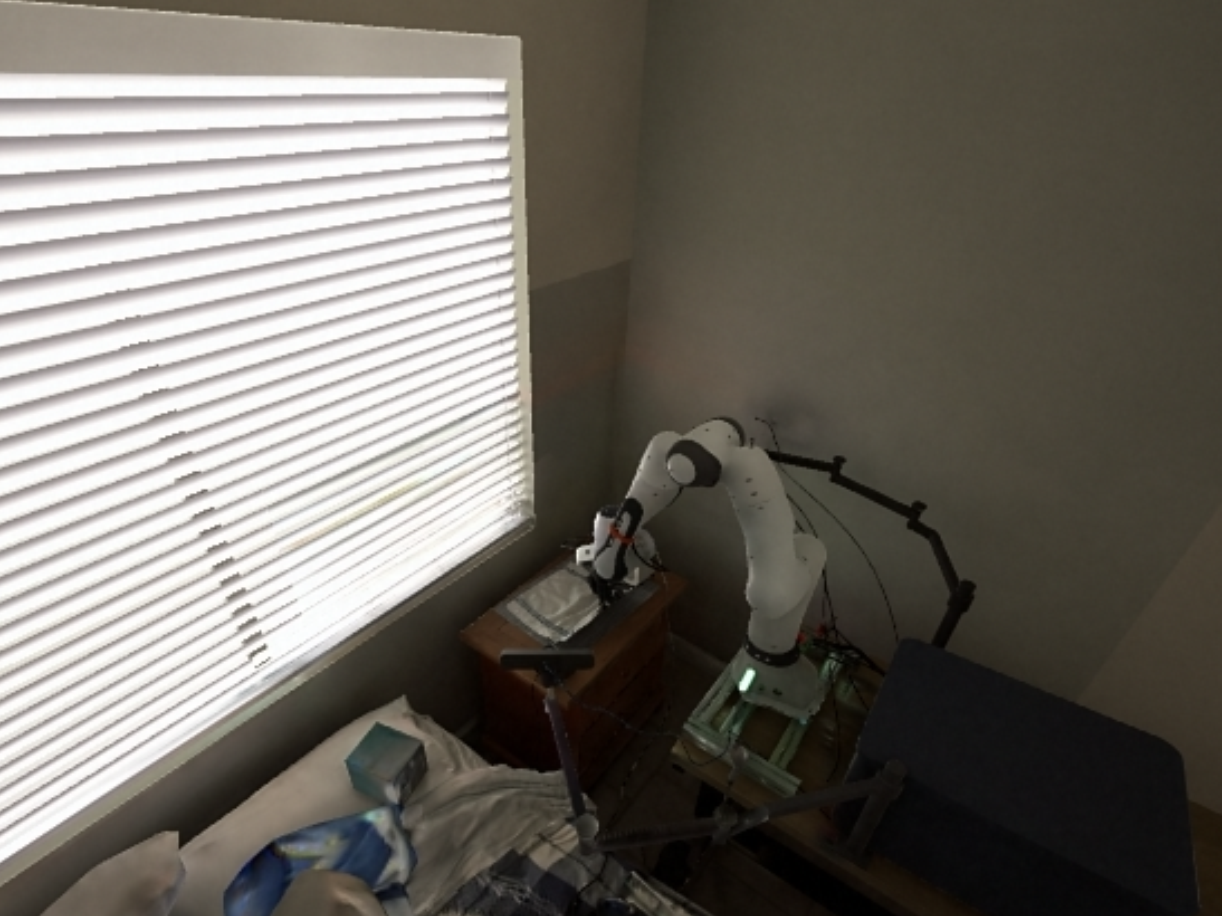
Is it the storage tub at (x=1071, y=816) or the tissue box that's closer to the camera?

The storage tub.

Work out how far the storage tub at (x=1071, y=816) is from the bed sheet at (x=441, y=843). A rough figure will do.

Approx. 1.2 m.

